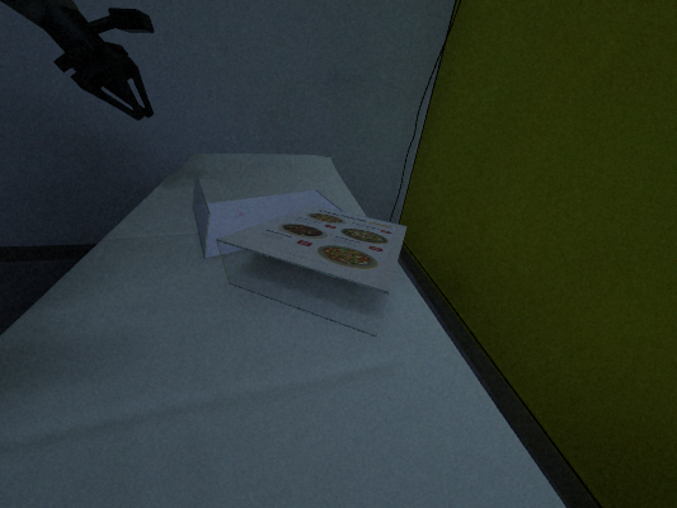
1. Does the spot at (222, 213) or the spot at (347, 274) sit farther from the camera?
the spot at (222, 213)
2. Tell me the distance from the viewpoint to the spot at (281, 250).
289mm
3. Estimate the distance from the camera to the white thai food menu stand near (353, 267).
280mm
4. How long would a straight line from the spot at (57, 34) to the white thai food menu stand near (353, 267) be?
544mm
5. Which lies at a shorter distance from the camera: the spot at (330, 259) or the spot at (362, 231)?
the spot at (330, 259)
